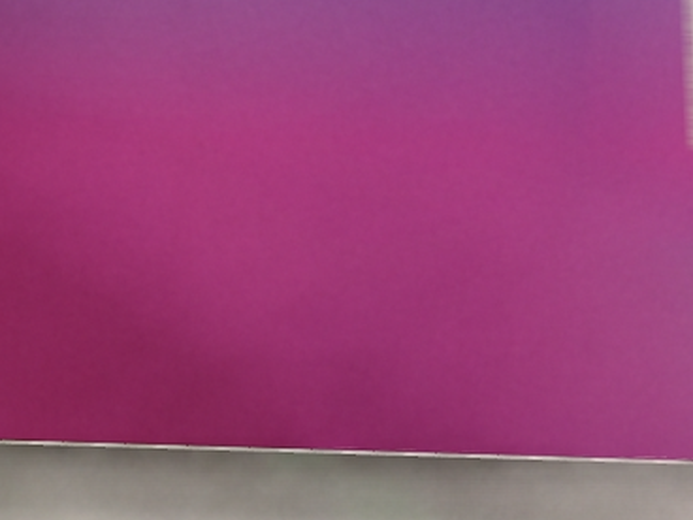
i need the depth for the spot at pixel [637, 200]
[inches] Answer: Maybe 5.9 in.
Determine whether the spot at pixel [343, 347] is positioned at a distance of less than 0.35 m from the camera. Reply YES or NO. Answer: YES
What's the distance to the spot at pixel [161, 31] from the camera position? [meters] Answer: The depth is 0.163 m.
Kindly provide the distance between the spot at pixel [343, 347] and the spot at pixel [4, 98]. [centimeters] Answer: They're about 6.9 cm apart.
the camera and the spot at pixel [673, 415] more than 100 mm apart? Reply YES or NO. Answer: YES
